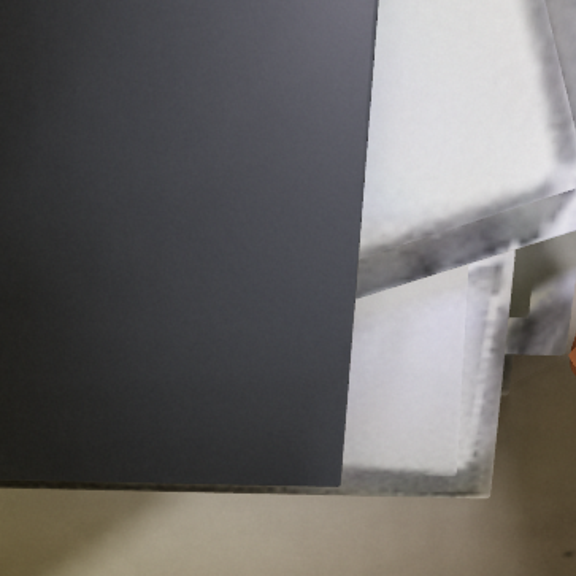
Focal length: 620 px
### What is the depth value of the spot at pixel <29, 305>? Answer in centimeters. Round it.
10 centimeters

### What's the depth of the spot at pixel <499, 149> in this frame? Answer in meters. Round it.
0.09 meters

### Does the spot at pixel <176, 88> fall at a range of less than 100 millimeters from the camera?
yes

